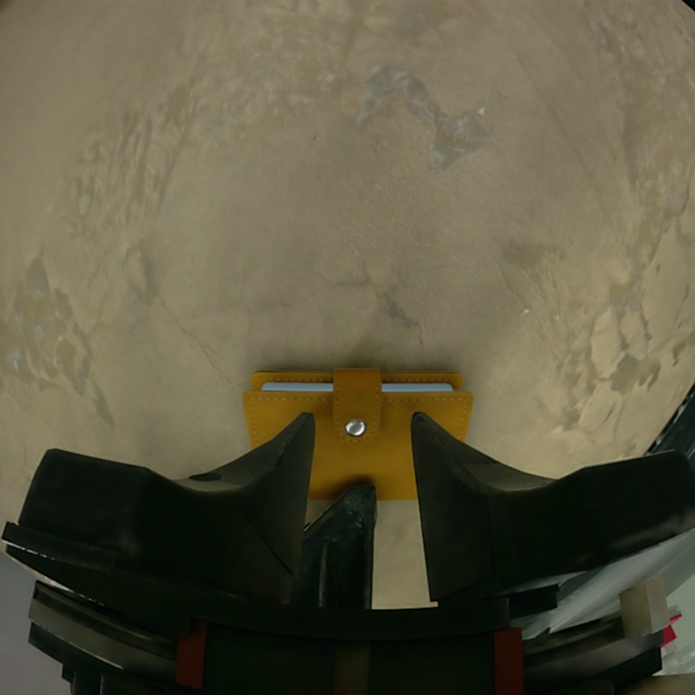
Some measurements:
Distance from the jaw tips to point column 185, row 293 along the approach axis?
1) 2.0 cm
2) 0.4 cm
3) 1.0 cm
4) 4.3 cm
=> 4
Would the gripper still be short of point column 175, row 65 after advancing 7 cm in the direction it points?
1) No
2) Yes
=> 2
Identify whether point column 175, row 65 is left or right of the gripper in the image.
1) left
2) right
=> 1
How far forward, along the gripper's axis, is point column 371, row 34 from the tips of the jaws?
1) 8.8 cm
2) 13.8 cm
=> 1
